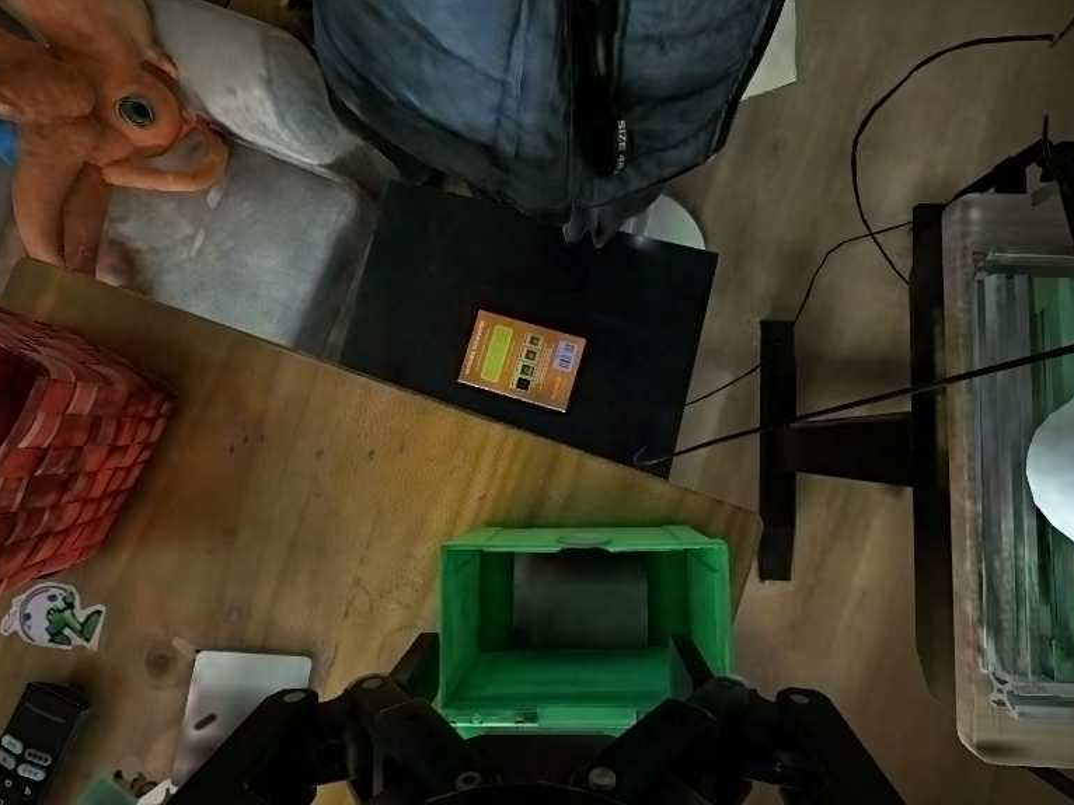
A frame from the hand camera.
From the image, estimate how long the orange book really is.
A: 19.4 centimeters
B: 10.1 centimeters
C: 37.4 centimeters
D: 72.1 centimeters
-> A: 19.4 centimeters
Which one is more distant from the lens: the orange book or the black remote control at 38,763?
A: the orange book
B: the black remote control
-> A: the orange book
What would you say the width of the orange book is?
A: 7.0 centimeters
B: 13.1 centimeters
C: 3.7 centimeters
-> B: 13.1 centimeters
Please give distance of the orange book at 532,359 from the black remote control at 38,763.
A: 108.3 centimeters
B: 25.6 centimeters
C: 67.0 centimeters
D: 41.4 centimeters
-> C: 67.0 centimeters
